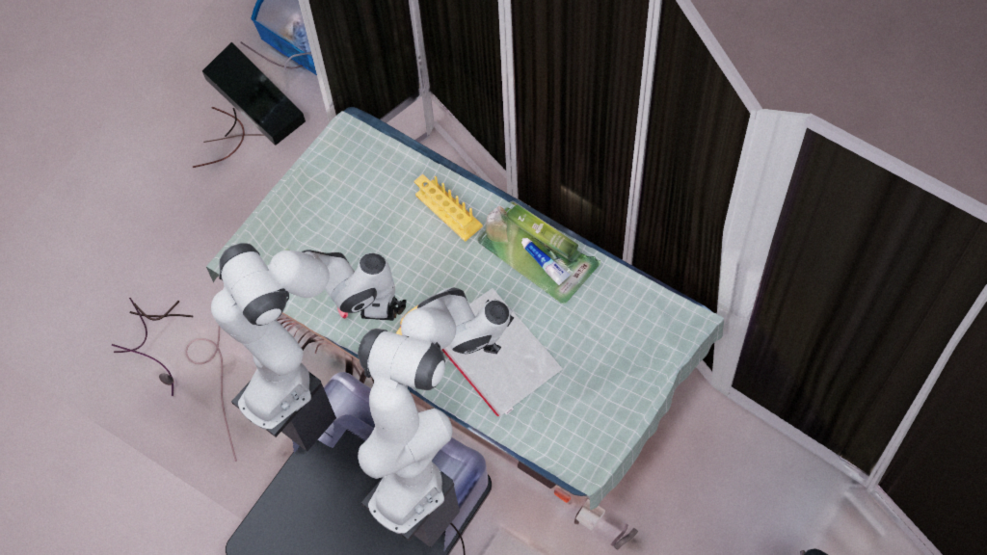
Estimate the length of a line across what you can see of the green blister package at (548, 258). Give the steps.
Physical size ≈ 36.1 cm
Opposite edges: (488, 214), (582, 283)
Size in the image = √((582 - 488)² + (283 - 214)²) = 117 px
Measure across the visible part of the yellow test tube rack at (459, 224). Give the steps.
Physical size ≈ 24.6 cm
Opposite edges: (417, 178), (476, 232)
Size in the image = √((476 - 417)² + (232 - 178)²) = 80 px
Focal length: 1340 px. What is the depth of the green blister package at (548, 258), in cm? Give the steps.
Distance = focal length · physical size / size in the image = 1340 · 36.1 / 117 = 413.5 cm
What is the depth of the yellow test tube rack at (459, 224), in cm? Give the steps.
Distance = focal length · physical size / size in the image = 1340 · 24.6 / 80 = 412.1 cm
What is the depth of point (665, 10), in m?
3.377
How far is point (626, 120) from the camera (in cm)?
397.9
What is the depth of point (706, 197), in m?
3.674
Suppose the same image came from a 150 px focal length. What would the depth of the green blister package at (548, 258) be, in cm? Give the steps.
Distance = focal length · physical size / size in the image = 150 · 36.1 / 117 = 46.3 cm
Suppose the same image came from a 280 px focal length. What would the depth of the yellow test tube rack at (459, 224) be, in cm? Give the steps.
Distance = focal length · physical size / size in the image = 280 · 24.6 / 80 = 86.1 cm
